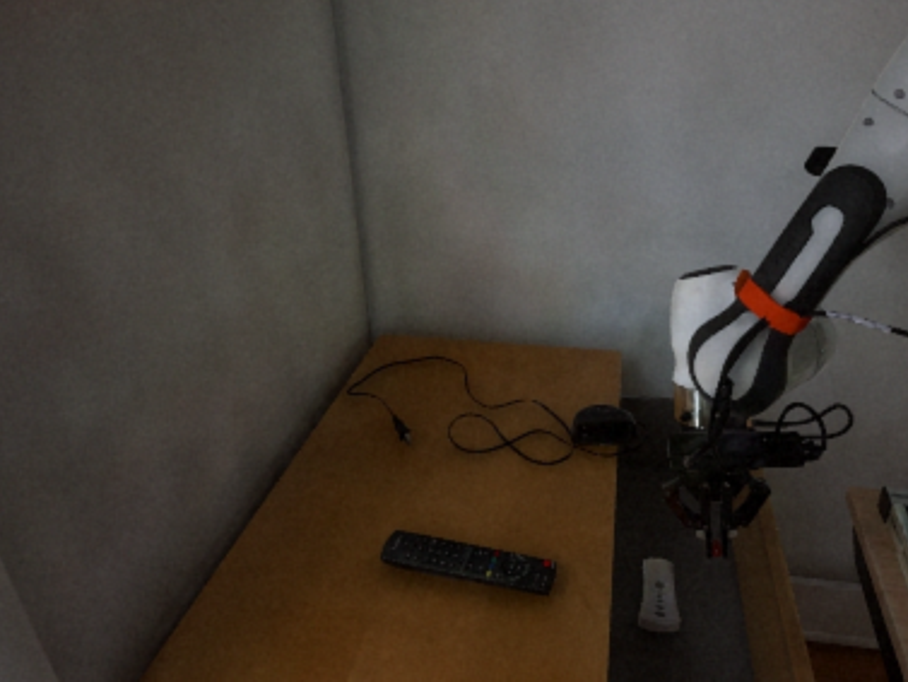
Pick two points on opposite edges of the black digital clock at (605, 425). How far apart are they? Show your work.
Real span ≈ 10.0 cm
Edges: (570, 425), (635, 425)
Apparent span = 635 - 570 = 65 px
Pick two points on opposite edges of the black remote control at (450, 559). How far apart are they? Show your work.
Real span ≈ 21.3 cm
Edges: (383, 546), (554, 580)
Apparent span = √((554 - 383)² + (580 - 546)²) = 174 px
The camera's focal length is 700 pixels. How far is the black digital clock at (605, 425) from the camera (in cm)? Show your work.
Distance from the camera = focal length × real span / apparent span = 700 × 10.0 / 65 = 107.7 cm
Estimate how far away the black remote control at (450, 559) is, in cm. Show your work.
Distance from the camera = focal length × real span / apparent span = 700 × 21.3 / 174 = 85.7 cm
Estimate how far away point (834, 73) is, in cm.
113.5
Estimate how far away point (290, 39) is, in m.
1.036
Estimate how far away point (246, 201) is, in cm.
93.5
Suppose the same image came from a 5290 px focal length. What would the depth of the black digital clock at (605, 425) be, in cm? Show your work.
Distance from the camera = focal length × real span / apparent span = 5290 × 10.0 / 65 = 813.8 cm
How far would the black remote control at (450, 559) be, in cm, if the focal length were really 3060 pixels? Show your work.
Distance from the camera = focal length × real span / apparent span = 3060 × 21.3 / 174 = 374.6 cm
